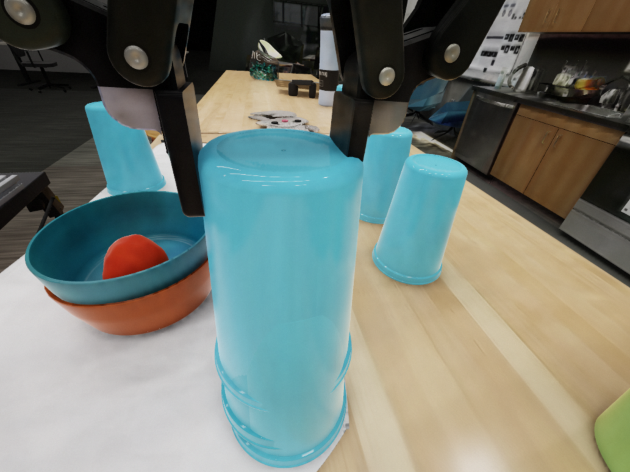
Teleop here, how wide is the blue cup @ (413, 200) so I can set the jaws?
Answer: Approximately 5.9 cm
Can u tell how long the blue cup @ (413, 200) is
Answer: Approximately 12.8 cm
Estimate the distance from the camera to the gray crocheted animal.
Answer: Approximately 76.6 cm
